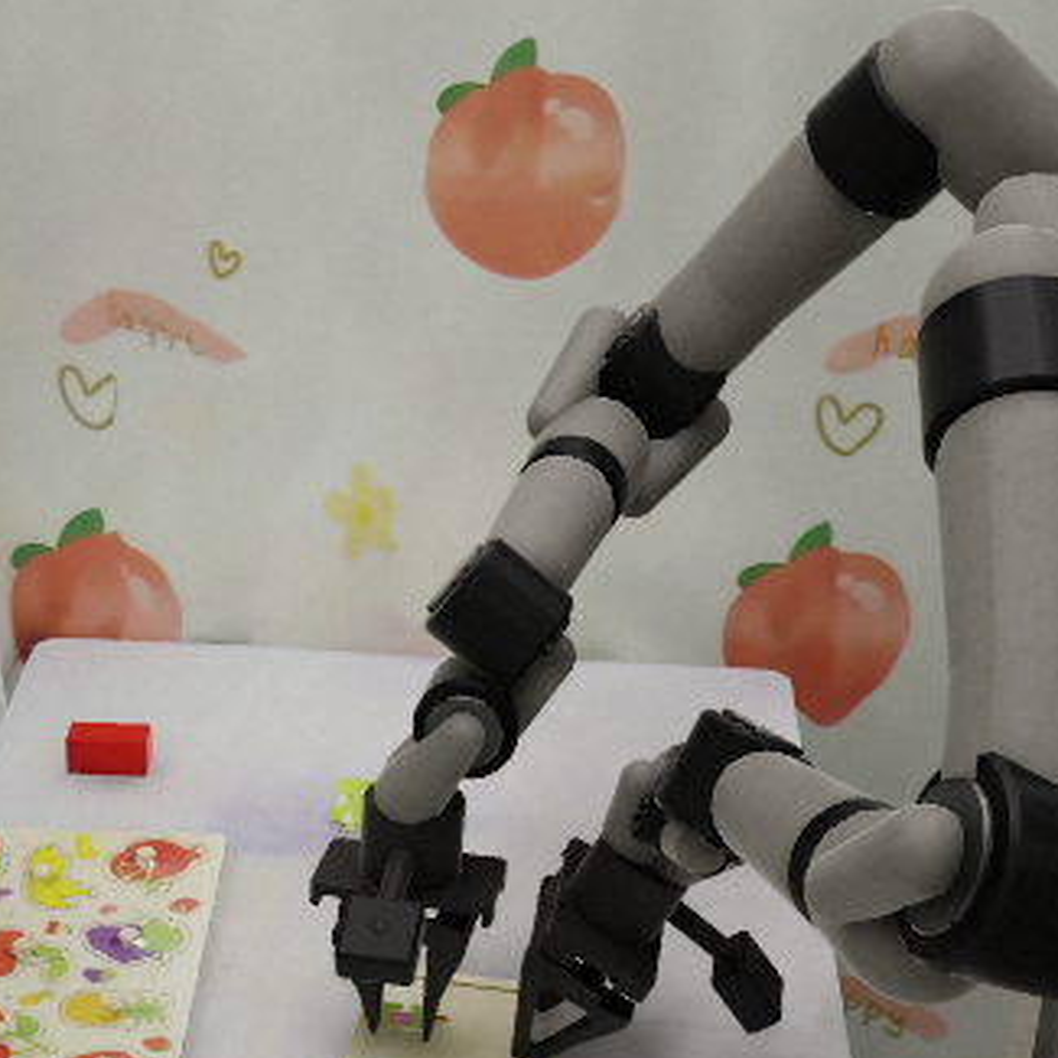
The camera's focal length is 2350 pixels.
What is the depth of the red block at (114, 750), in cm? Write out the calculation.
Physical span: about 6.1 cm
Endpoints: (65, 750), (153, 750)
Span in the image = 153 - 65 = 88 px
Depth = focal length * physical span / span in the image = 2350 * 6.1 / 88 = 162.9 cm
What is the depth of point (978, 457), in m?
0.96
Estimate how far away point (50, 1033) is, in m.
1.35
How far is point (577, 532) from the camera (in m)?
1.31
